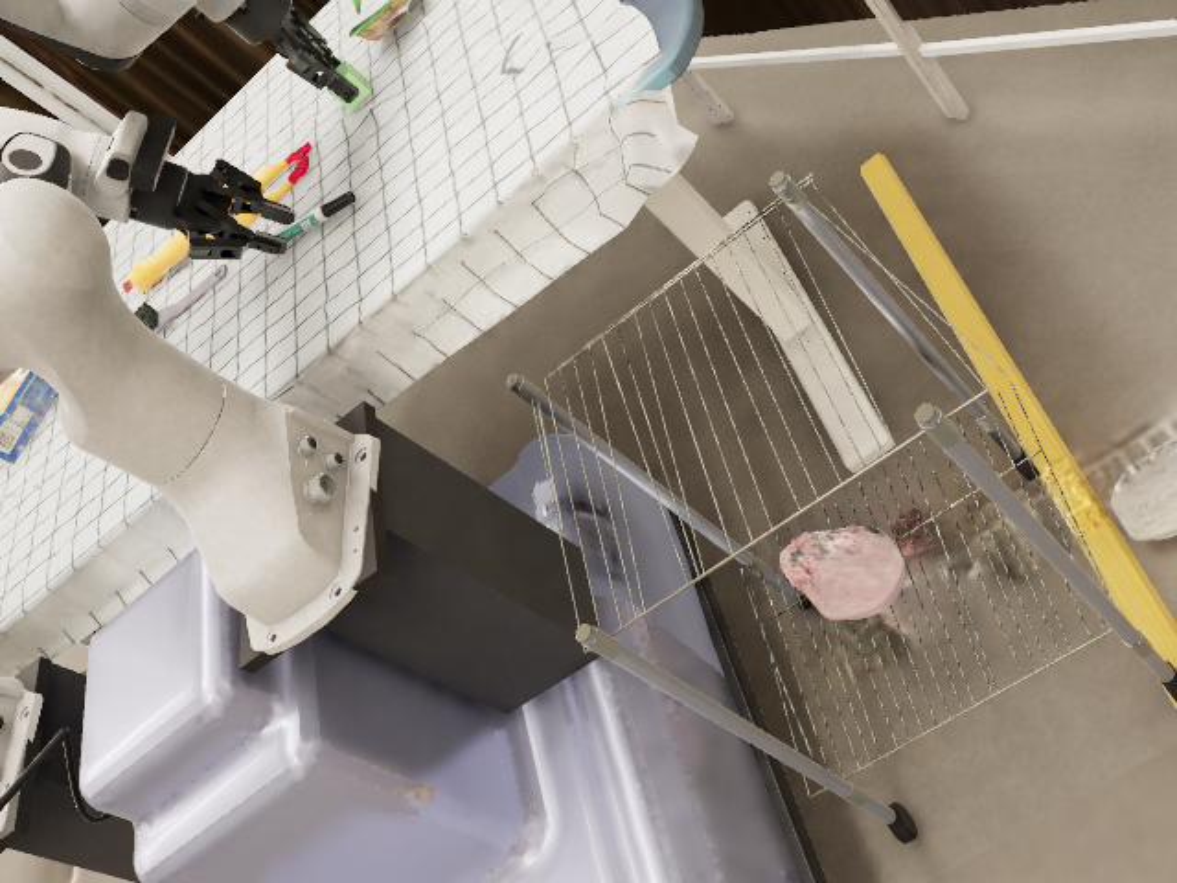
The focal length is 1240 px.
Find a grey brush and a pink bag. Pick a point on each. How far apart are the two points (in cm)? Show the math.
Grey brush: pixel (146, 313), depth ≈ 155.2 cm
Pink bag: pixel (821, 569), depth ≈ 140.2 cm
Offset across the image ≈ 87.2 cm
Depth offset = 155.2 − 140.2 = 15.0 cm
Distance = √(offset across the image² + depth offset²) = √(87.2² + 15.0²) = 88.5 cm
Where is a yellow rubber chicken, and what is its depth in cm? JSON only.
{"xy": [155, 267], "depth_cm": 161.9}
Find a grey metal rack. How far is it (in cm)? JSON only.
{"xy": [959, 449], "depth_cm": 94.0}
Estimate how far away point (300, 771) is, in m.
1.077
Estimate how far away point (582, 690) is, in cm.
128.9
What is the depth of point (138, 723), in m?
1.106
